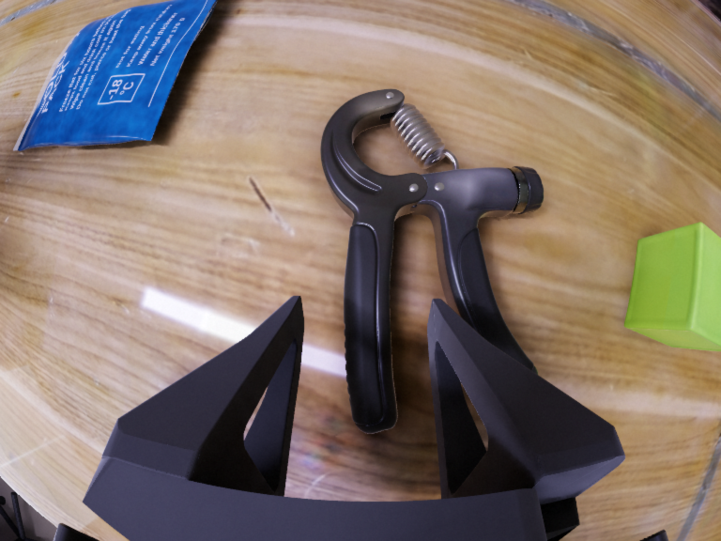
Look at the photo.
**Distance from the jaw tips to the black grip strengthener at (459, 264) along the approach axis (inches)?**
0.9 inches

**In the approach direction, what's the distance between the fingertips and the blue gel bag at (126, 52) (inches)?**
4.5 inches

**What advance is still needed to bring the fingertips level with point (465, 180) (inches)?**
1.9 inches

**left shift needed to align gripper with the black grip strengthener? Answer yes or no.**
No

